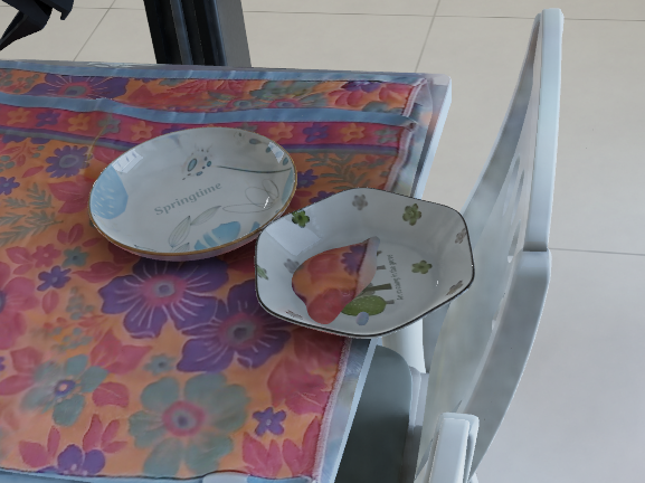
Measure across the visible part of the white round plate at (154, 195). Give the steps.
Actual size ~ 20.4 cm
Edge pixels: (89, 215), (297, 173)
Size in pixels = sqrt((297 - 89)**2 + (215 - 173)**2) = 212 px
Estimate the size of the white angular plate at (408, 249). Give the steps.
Actual size ~ 19.3 cm
Edge pixels: (255, 262), (473, 262)
Size in pixels = 473 - 255 = 218 px
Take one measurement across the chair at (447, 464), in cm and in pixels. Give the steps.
Actual size ~ 2.8 cm
Edge pixels: (428, 459), (469, 471)
Size in pixels = sqrt((469 - 428)**2 + (471 - 459)**2) = 43 px
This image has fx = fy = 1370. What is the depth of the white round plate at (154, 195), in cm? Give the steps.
Depth = focal length * actual size / size in pixels = 1370 * 20.4 / 212 = 131.8 cm
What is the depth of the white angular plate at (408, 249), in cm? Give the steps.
Depth = focal length * actual size / size in pixels = 1370 * 19.3 / 218 = 121.3 cm
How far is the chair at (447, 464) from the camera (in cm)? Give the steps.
Depth = focal length * actual size / size in pixels = 1370 * 2.8 / 43 = 89.2 cm
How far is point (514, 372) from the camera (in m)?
1.051
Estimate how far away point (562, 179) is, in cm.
254.1
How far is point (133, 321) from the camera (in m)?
1.219
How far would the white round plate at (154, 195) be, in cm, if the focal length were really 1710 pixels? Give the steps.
Depth = focal length * actual size / size in pixels = 1710 * 20.4 / 212 = 164.5 cm
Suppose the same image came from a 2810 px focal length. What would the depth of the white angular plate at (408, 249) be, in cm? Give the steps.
Depth = focal length * actual size / size in pixels = 2810 * 19.3 / 218 = 248.8 cm
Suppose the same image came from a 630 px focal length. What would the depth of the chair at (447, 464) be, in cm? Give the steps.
Depth = focal length * actual size / size in pixels = 630 * 2.8 / 43 = 41.0 cm
